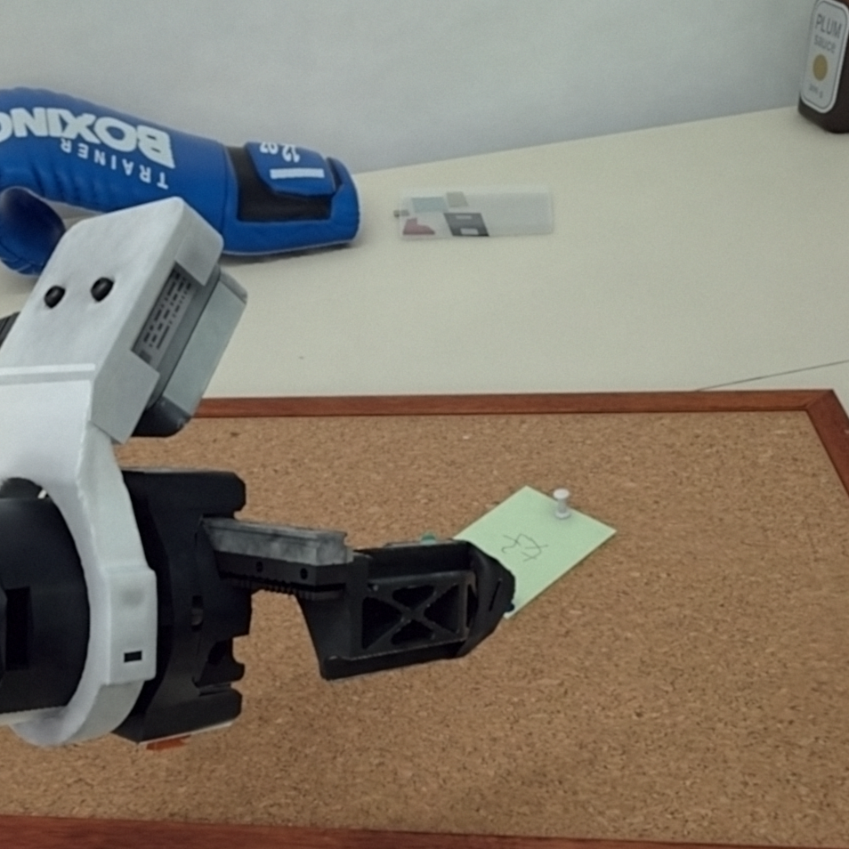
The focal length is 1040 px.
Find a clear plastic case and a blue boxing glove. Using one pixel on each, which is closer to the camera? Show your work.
Clear plastic case: at (430, 215), depth ~ 77.7 cm
Blue boxing glove: at (35, 146), depth ~ 68.8 cm
Depths: 68.8 < 77.7
Closer to the camera: blue boxing glove
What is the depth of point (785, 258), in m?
0.699
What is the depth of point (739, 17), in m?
0.887
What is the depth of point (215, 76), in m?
0.823
